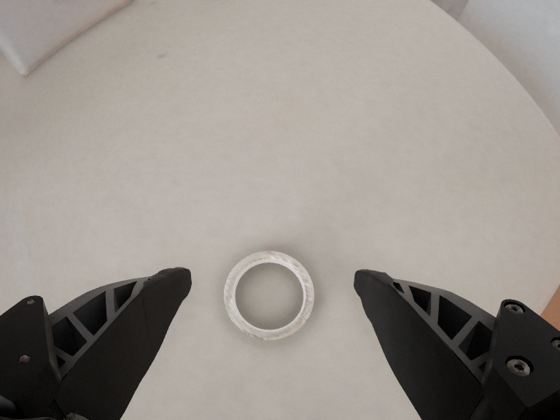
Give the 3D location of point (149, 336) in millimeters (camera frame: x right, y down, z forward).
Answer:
(-41, 40, 77)

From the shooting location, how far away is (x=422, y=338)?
0.061m

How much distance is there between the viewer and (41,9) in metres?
0.172

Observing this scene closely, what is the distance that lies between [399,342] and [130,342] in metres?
0.076

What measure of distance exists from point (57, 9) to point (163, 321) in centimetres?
33.8

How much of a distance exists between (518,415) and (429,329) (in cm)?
3.4

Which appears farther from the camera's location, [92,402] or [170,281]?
[170,281]

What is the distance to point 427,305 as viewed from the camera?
0.253ft

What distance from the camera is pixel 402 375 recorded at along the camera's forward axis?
68 mm

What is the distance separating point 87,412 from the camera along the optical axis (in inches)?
1.60

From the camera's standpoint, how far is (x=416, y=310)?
6.6 centimetres

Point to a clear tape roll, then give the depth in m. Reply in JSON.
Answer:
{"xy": [281, 260], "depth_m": 0.144}

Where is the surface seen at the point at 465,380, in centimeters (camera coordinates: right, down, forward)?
(3.7, 3.4, 4.2)

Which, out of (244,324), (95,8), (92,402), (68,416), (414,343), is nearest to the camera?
(68,416)

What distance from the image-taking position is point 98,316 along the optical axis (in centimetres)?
6.9

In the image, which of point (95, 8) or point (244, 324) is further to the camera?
point (95, 8)

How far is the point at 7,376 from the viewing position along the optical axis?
0.086ft

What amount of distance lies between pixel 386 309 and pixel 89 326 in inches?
3.60
